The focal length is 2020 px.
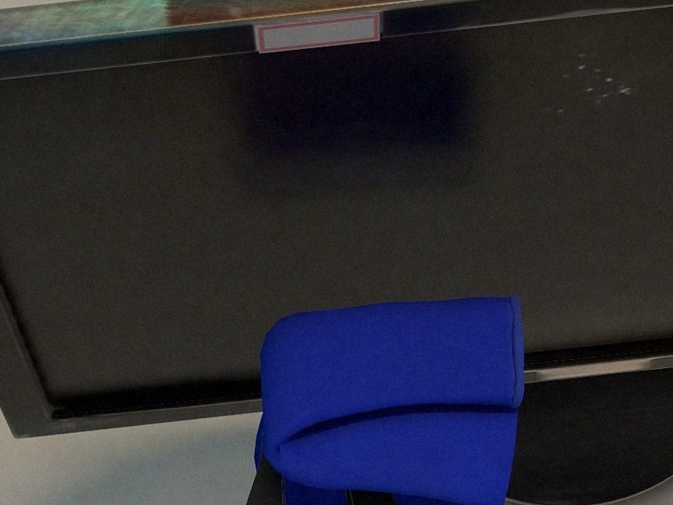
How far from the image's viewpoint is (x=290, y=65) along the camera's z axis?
0.726 metres

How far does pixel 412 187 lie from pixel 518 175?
0.141 feet

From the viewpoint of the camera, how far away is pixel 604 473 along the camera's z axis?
1.054m

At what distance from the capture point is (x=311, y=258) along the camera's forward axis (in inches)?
33.82

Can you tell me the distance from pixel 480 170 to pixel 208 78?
134 mm

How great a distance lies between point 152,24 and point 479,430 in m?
0.186

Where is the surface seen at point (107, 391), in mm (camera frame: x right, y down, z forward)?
(-109, 66, 957)

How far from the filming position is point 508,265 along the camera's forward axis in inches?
34.83

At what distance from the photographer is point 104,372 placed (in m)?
0.938

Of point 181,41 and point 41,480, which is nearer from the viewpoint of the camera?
point 181,41

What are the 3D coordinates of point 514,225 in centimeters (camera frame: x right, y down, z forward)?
(7.5, -1.1, 85.3)

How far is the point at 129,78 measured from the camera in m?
0.722

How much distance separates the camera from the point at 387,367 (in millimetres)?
728

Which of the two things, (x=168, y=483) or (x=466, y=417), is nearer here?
(x=466, y=417)

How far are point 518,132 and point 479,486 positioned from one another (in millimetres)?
148

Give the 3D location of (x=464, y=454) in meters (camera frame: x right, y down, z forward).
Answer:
(0.045, 0.072, 0.720)

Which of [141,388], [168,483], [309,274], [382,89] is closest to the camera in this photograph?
[382,89]

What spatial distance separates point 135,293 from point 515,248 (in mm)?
165

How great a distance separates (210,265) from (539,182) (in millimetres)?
144

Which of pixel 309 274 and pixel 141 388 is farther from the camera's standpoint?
pixel 141 388

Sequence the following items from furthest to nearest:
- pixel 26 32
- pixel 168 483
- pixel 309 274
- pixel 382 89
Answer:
pixel 168 483 → pixel 309 274 → pixel 382 89 → pixel 26 32

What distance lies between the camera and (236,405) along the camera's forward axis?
0.968 metres

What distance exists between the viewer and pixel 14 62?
69.2 centimetres
